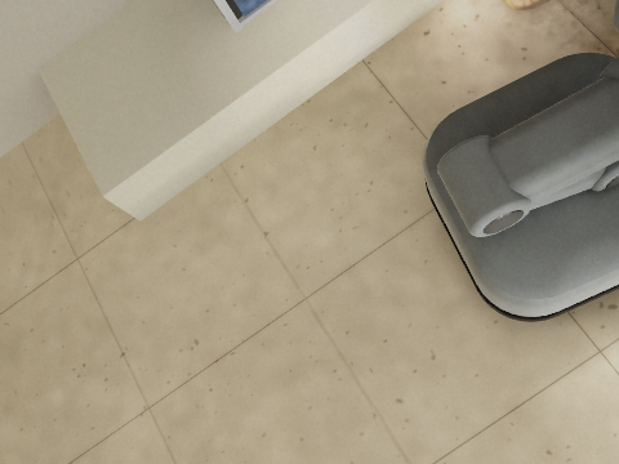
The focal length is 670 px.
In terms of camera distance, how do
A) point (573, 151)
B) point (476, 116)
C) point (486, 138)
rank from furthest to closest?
1. point (476, 116)
2. point (486, 138)
3. point (573, 151)

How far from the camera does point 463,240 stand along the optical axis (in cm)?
166.8

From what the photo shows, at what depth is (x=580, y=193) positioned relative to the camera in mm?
1596

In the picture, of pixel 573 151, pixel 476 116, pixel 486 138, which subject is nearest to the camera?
pixel 573 151

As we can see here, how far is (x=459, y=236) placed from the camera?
5.522 feet

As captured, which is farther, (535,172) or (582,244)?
(582,244)

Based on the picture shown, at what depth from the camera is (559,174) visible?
144.9cm

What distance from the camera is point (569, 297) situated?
1582 millimetres

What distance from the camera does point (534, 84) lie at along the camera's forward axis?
1.718 meters

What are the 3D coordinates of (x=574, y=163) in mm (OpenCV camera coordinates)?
(576, -149, 1437)

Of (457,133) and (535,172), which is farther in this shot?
(457,133)

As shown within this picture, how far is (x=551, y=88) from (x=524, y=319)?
1.949ft

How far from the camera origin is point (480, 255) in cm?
163.4

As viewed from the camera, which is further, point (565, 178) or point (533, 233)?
point (533, 233)

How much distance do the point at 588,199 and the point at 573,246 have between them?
124 mm

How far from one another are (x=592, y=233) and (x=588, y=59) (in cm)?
47.0

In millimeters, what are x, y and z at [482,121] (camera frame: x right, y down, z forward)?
(453, -285, 1723)

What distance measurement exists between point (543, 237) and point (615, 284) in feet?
0.790

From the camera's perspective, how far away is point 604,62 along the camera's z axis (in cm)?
168.9

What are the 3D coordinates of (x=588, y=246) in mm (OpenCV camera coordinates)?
(658, 35, 1557)

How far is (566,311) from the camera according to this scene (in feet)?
5.631

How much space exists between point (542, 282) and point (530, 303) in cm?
6.0

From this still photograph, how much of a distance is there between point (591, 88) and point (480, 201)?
1.132 feet
